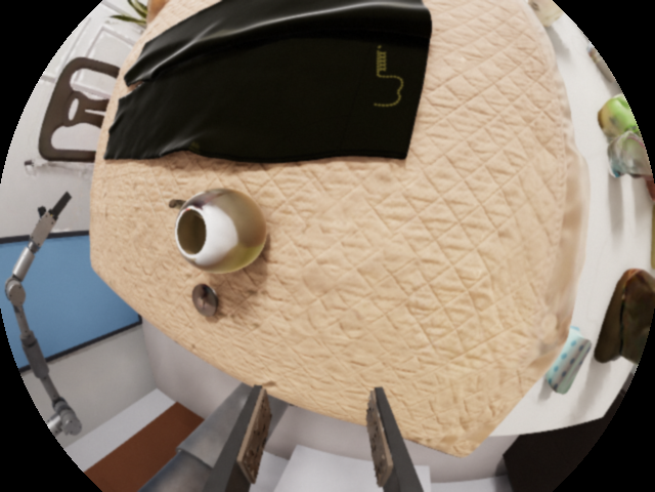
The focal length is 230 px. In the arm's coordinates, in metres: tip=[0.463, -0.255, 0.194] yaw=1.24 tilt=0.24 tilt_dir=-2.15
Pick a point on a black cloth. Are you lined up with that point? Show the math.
Black cloth: pixel (263, 97)
Going straight down, the gripper lands at: (352, 316)
Offset right in the image ≈ -0.101 m
Offset up in the image ≈ 0.245 m
Image right, in the arm's axes = (cos(yaw), sin(yaw)) = (cos(1.24), sin(1.24)) = (0.325, 0.946)
Image up, in the arm's axes = (-sin(yaw), cos(yaw)) = (-0.946, 0.325)
Move = offset right * image right + offset up * image up = -0.101 * (0.325, 0.946) + 0.245 * (-0.946, 0.325) = (-0.265, -0.016) m
Target = tip + move = (0.463, -0.255) + (-0.265, -0.016) = (0.198, -0.271) m
Distance to move = sqrt((-0.265)^2 + (-0.016)^2) = 0.265 m
Lined up (within 0.02 m)? 0.265 >= 0.02, so no
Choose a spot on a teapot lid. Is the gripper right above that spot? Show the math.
Teapot lid: pixel (206, 305)
Going straight down, the gripper lands at: (352, 316)
Offset right in the image ≈ -0.181 m
Offset up in the image ≈ -0.007 m (measured in the arm's xy plane; from this camera angle, the point appears above the landing spot)
Image right, in the arm's axes = (cos(yaw), sin(yaw)) = (cos(1.24), sin(1.24)) = (0.325, 0.946)
Image up, in the arm's axes = (-sin(yaw), cos(yaw)) = (-0.946, 0.325)
Move = offset right * image right + offset up * image up = -0.181 * (0.325, 0.946) + (-0.007) * (-0.946, 0.325) = (-0.052, -0.174) m
Target = tip + move = (0.463, -0.255) + (-0.052, -0.174) = (0.411, -0.429) m
Distance to move = sqrt((-0.052)^2 + (-0.174)^2) = 0.182 m
Lined up (within 0.02 m)? 0.182 >= 0.02, so no
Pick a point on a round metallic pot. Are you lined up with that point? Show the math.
Round metallic pot: pixel (203, 236)
Going straight down, the gripper lands at: (352, 316)
Offset right in the image ≈ -0.165 m
Offset up in the image ≈ 0.082 m
Image right, in the arm's axes = (cos(yaw), sin(yaw)) = (cos(1.24), sin(1.24)) = (0.325, 0.946)
Image up, in the arm's axes = (-sin(yaw), cos(yaw)) = (-0.946, 0.325)
Move = offset right * image right + offset up * image up = -0.165 * (0.325, 0.946) + 0.082 * (-0.946, 0.325) = (-0.131, -0.129) m
Target = tip + move = (0.463, -0.255) + (-0.131, -0.129) = (0.332, -0.384) m
Distance to move = sqrt((-0.131)^2 + (-0.129)^2) = 0.184 m
Lined up (within 0.02 m)? 0.184 >= 0.02, so no
